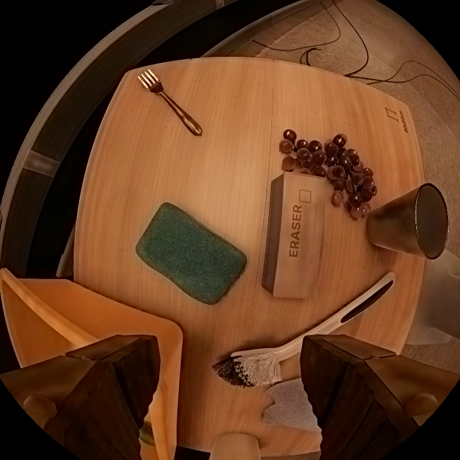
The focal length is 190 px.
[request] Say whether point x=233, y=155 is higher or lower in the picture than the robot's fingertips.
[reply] Point x=233, y=155 is higher in the picture.
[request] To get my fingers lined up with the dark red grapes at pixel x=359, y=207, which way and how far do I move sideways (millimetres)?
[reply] About 158 mm to the right.
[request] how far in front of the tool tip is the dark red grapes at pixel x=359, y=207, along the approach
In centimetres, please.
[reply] 11.2 cm forward.
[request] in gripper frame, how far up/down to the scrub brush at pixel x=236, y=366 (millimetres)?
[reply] You'd move 88 mm down.
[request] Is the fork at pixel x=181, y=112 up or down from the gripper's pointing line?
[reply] Move the gripper up.
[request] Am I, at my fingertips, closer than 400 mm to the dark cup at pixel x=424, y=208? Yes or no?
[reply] yes
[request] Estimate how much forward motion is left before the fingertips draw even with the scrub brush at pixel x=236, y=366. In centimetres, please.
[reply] 9.8 cm along the approach axis.
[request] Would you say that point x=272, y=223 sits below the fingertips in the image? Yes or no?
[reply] No.
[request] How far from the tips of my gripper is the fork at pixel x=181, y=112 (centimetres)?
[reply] Looks like 27.6 cm.
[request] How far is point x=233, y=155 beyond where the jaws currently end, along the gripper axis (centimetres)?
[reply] Around 13.9 cm to go.
